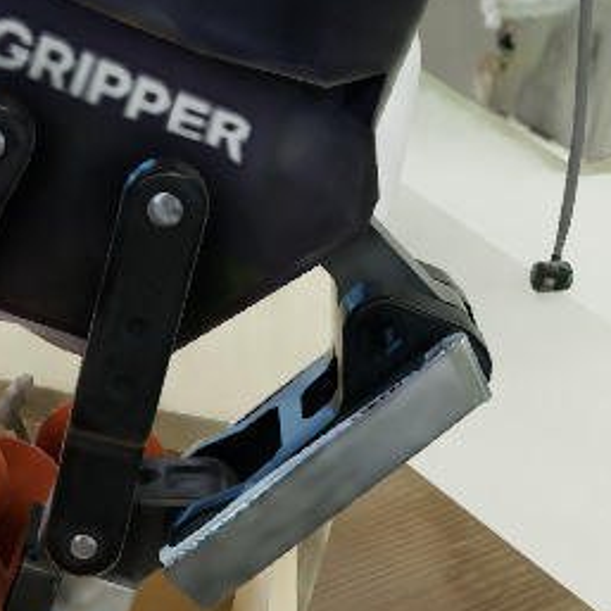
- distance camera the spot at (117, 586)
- 24.4 cm
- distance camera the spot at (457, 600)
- 45.3 cm
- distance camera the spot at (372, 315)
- 22.4 cm
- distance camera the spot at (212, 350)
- 32.9 cm
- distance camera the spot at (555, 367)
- 207.4 cm
